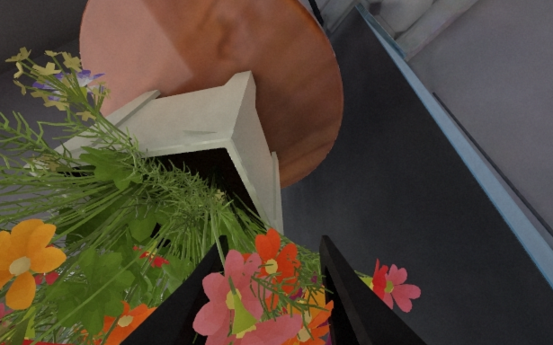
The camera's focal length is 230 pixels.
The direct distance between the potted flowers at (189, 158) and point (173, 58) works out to 4.3 inches.
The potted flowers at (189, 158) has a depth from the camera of 7.8 inches.
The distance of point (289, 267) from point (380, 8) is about 36.7 inches.
